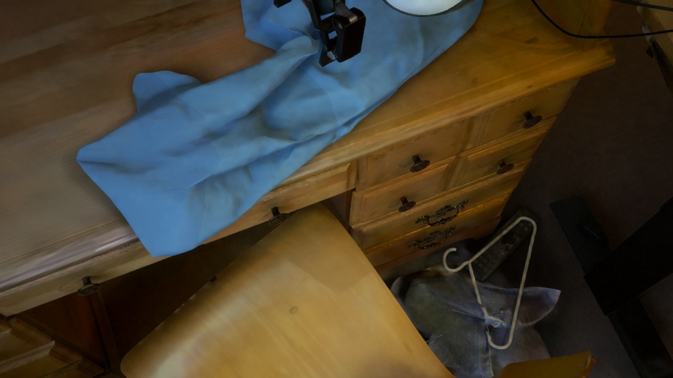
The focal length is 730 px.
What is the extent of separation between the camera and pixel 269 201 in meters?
0.995

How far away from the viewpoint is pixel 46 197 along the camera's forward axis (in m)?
0.924

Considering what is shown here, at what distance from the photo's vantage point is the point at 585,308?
167.3 centimetres

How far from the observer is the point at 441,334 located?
1550mm

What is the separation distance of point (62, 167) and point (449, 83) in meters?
0.522

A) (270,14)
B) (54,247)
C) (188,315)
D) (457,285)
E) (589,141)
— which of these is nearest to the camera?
(54,247)

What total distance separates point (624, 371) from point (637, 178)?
47.9cm

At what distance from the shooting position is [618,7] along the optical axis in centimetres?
199.1

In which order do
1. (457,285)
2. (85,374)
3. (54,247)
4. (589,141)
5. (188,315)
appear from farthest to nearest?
1. (589,141)
2. (457,285)
3. (85,374)
4. (188,315)
5. (54,247)

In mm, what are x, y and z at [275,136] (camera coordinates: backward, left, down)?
(-919, 76, -66)

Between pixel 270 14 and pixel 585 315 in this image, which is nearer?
pixel 270 14

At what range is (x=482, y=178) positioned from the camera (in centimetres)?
133.0

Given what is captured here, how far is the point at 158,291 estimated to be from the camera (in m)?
1.679

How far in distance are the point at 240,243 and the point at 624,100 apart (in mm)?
1042

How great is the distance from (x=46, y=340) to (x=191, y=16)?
0.581m

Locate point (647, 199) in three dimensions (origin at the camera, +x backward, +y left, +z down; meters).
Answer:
(-1.778, -0.755, 0.025)

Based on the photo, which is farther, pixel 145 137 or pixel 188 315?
pixel 188 315

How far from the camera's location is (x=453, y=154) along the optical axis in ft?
3.790

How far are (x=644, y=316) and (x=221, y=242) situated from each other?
3.163 ft

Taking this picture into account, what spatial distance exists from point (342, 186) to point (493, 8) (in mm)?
332

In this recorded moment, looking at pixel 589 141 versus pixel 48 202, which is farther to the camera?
pixel 589 141

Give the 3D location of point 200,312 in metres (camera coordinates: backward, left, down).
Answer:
(-1.222, 0.227, 0.206)

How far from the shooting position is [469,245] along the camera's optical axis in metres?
1.729
